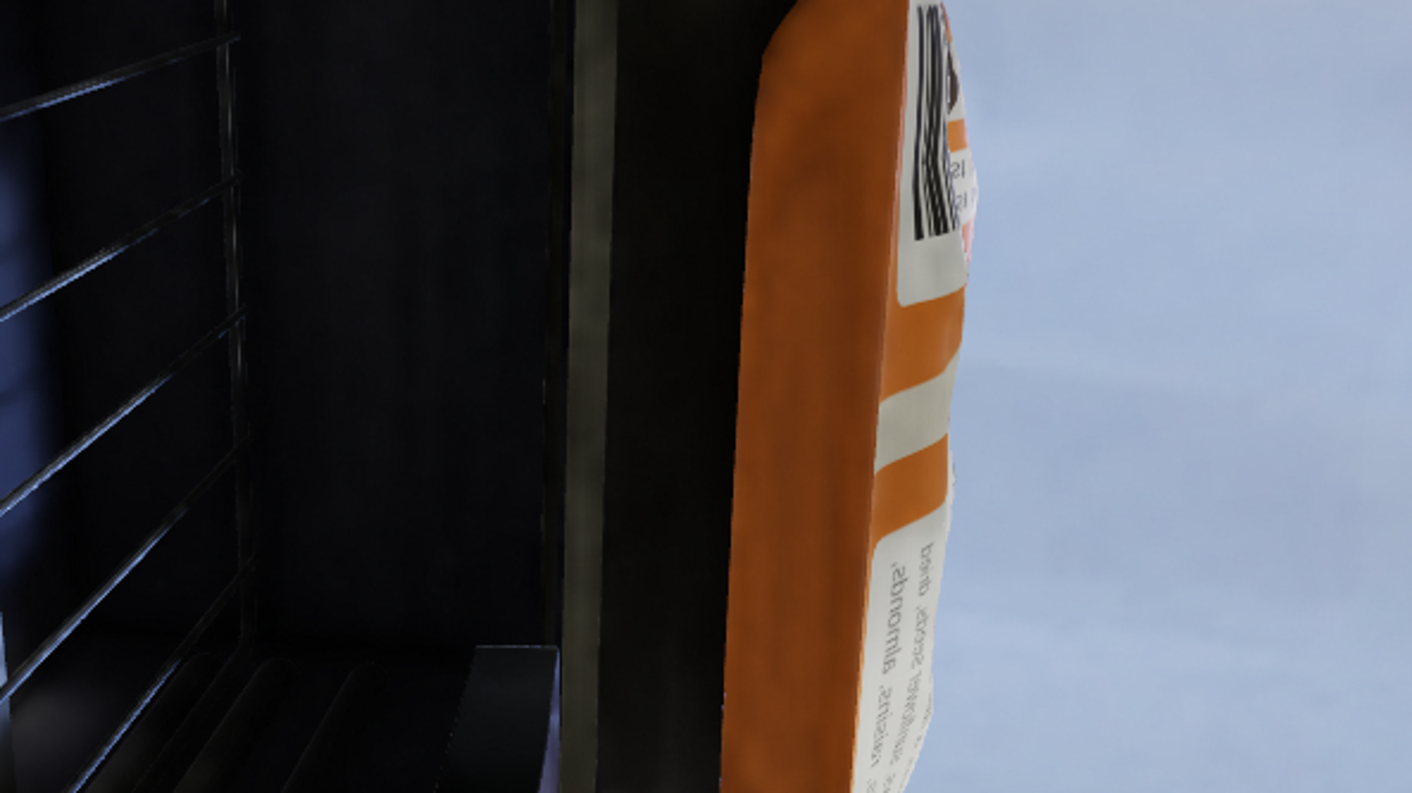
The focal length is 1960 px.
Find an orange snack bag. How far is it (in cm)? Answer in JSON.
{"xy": [832, 103], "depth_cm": 18.8}
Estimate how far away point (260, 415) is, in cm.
44.6
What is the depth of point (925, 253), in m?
0.192
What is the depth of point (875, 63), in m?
0.182
